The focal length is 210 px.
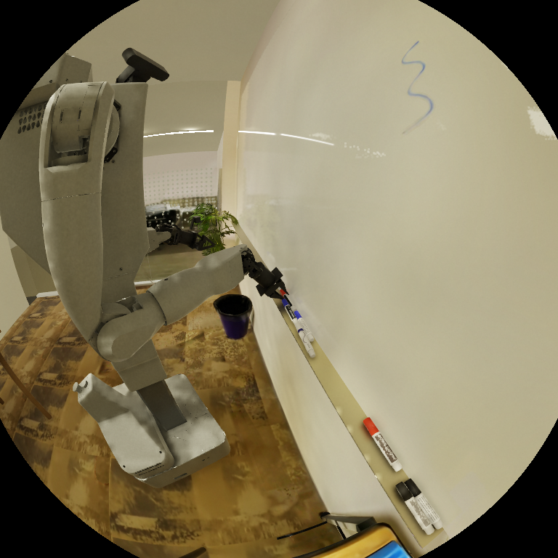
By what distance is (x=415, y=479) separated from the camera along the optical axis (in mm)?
208

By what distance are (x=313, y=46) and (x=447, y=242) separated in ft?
2.16

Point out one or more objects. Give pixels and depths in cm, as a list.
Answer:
- purple black container [241, 305]: 182.4 cm
- potted plant [216, 239]: 197.6 cm
- red-capped marker [381, 442]: 29.5 cm

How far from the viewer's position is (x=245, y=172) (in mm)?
1458

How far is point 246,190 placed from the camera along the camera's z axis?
4.731ft

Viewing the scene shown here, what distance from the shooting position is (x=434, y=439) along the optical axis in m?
0.20

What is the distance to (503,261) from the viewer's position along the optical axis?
135 millimetres

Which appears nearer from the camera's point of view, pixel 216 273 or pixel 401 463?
pixel 401 463

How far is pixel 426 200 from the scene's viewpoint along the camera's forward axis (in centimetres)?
22.5

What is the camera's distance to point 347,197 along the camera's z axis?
15.55 inches

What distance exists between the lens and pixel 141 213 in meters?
0.41

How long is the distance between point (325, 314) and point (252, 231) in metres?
0.94

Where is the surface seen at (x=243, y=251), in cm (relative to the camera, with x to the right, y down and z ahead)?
(-10.6, -8.2, 64.0)

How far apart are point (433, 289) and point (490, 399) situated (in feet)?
0.55

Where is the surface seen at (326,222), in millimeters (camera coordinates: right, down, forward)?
(112, -133, 487)

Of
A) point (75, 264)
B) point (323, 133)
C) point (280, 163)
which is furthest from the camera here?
point (280, 163)

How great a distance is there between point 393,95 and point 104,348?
0.67 meters

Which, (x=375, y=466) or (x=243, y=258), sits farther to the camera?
(x=243, y=258)
